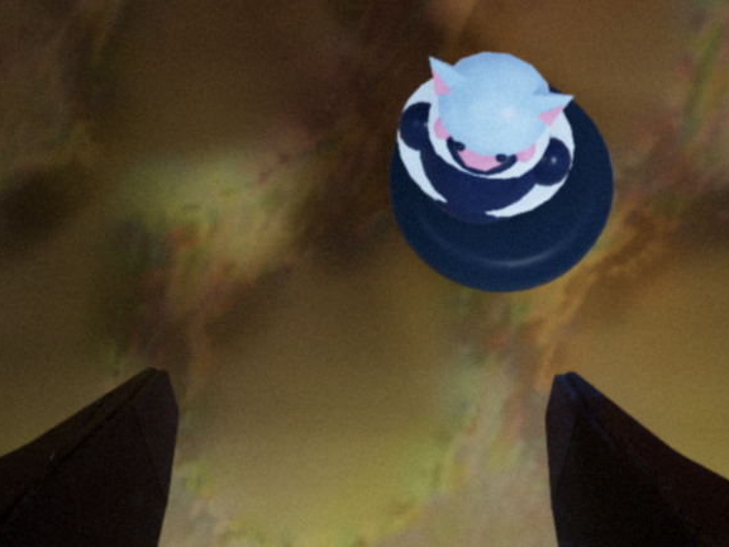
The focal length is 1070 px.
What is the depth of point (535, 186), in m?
0.197
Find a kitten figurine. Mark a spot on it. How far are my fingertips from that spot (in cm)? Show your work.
Where the fingertips would meet: pixel (357, 360), depth ≈ 14.4 cm
Kitten figurine: pixel (522, 156), depth ≈ 18.2 cm
Forward = object depth - fingertip depth = 18.2 - 14.4 = 3.8 cm
Right of the fingertips ≈ 2.7 cm
Down from the fingertips ≈ -3.2 cm
Total distance = sqrt(forward^2 + right^2 + down^2) = sqrt(3.8^2 + 2.7^2 + (-3.2)^2) = 5.7 cm
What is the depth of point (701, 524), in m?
0.089
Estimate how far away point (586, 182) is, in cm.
21.2
